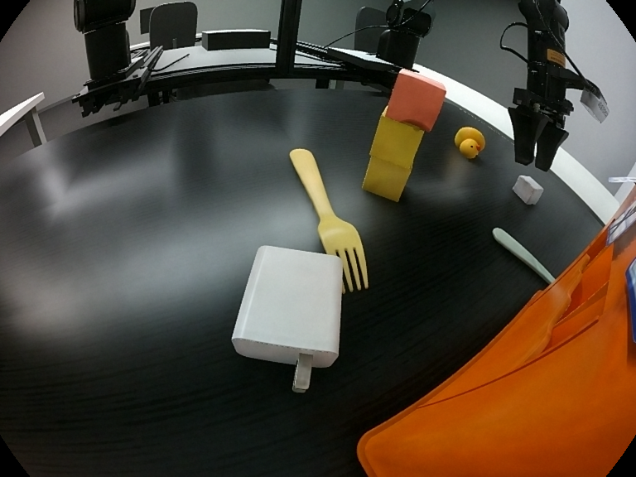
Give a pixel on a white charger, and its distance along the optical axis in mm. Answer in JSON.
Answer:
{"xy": [304, 307], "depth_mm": 105}

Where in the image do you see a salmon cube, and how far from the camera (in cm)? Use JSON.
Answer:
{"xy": [407, 107], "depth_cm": 15.4}

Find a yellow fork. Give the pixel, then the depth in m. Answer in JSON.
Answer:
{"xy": [332, 227], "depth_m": 0.162}

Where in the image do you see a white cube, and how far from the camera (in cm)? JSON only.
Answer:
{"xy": [522, 186], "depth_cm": 26.5}

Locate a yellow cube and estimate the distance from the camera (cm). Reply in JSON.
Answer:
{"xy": [383, 172], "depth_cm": 19.9}

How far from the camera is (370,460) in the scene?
74mm

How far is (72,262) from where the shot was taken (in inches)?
4.88

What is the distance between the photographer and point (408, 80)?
0.462 feet

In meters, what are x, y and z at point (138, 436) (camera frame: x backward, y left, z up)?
(-0.073, 0.082, -0.091)

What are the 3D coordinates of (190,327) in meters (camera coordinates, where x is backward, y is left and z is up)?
(-0.117, 0.066, -0.046)

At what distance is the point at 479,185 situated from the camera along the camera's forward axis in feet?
0.879

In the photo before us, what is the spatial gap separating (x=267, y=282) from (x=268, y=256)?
15 millimetres

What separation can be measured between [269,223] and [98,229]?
5.44 inches

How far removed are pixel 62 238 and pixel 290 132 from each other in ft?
0.845

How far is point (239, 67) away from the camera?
480 millimetres

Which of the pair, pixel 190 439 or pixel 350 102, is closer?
pixel 190 439

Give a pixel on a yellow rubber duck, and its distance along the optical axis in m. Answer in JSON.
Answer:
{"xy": [469, 142], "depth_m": 0.304}

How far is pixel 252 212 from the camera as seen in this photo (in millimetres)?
180

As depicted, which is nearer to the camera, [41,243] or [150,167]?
[41,243]

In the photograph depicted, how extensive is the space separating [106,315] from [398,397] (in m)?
0.165

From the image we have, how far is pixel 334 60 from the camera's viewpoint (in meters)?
0.621

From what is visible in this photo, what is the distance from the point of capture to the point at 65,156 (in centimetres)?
21.0

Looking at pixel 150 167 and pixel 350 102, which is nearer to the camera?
pixel 150 167
